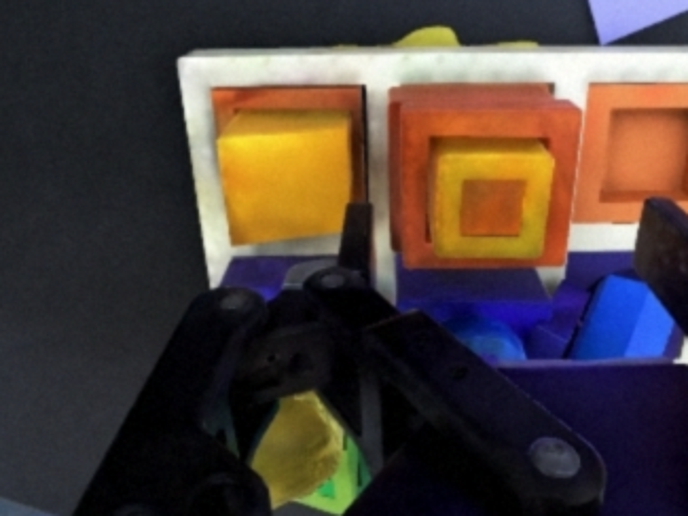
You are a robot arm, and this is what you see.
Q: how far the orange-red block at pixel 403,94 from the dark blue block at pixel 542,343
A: 0.098 m.
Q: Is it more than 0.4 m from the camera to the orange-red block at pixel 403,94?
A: No.
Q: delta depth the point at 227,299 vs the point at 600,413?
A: 0.027 m.
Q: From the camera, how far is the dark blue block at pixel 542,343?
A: 0.205 m.
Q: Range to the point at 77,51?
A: 0.226 m.
